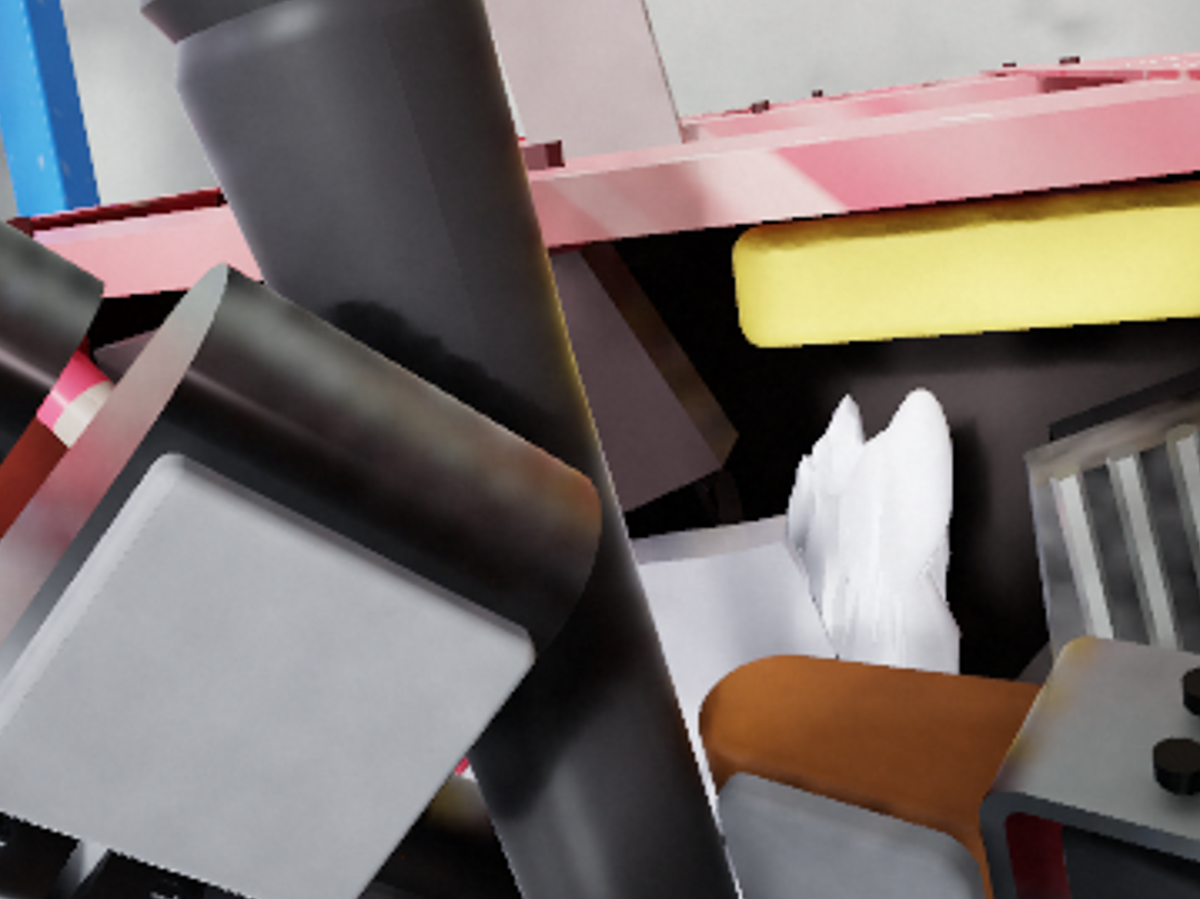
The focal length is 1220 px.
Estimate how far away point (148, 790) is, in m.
0.070
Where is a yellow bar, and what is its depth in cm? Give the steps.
Pixel: (1108, 265)
Edges: (1023, 197), (1033, 327)
Apparent size = √((1033 - 1023)² + (327 - 197)²) = 130 px
True size ≈ 1.7 cm
Depth = focal length · true size / apparent size = 1220 · 1.7 / 130 = 16.0 cm
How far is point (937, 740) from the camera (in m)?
0.107
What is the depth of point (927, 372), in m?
0.212
